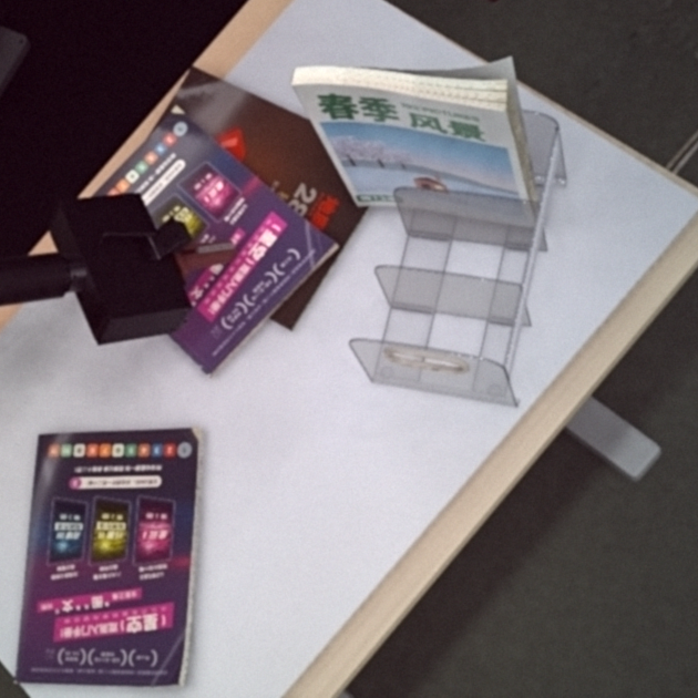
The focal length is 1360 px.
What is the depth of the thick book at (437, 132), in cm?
125.3
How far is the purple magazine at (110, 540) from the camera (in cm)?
136.0
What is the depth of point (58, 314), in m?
1.477
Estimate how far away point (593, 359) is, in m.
1.281
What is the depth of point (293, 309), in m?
1.378
